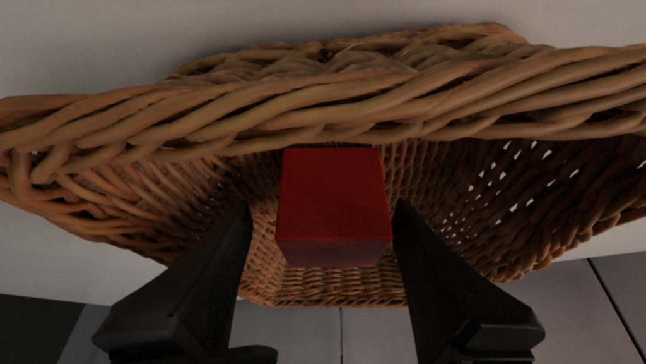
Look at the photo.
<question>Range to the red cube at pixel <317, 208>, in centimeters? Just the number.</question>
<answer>11.2</answer>
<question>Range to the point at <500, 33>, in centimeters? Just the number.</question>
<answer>8.7</answer>
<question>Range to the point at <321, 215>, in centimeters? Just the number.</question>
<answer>11.0</answer>
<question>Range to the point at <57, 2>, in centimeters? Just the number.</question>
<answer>9.4</answer>
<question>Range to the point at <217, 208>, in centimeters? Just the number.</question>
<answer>15.4</answer>
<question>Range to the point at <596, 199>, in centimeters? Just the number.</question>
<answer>8.8</answer>
